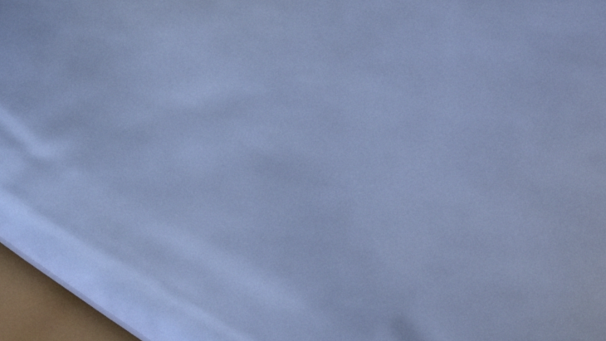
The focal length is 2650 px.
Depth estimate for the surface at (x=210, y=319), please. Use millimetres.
443
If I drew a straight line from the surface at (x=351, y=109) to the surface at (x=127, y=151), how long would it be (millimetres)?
43
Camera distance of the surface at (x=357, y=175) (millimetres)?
470
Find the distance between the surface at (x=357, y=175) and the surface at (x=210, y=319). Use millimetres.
44
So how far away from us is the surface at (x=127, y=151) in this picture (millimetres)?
466
